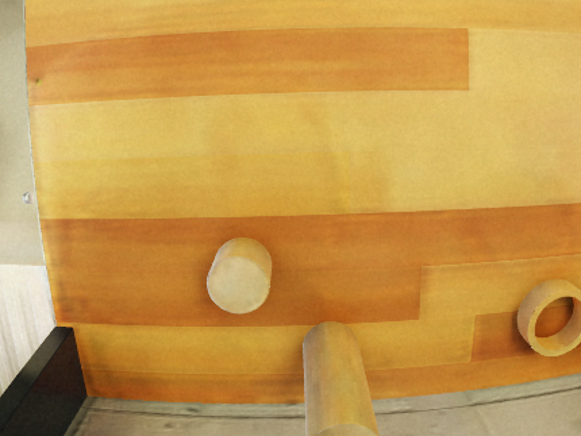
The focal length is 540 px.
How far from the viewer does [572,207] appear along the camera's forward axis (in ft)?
0.862

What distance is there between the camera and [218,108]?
0.251m

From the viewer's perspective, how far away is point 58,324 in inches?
11.09

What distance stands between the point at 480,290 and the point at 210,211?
0.483 ft

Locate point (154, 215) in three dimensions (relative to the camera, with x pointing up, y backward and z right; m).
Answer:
(0.001, -0.265, -0.068)

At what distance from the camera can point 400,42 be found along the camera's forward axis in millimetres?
242

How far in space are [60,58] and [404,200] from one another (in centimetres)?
18.6

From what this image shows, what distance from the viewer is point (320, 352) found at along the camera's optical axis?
0.816ft

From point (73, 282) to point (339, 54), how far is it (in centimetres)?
18.2

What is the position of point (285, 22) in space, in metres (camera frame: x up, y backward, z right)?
(0.091, -0.240, -0.002)

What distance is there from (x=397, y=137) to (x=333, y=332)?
0.102 meters

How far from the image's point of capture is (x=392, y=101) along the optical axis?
0.250 m

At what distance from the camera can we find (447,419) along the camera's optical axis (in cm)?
26.7

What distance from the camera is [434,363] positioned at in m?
0.286
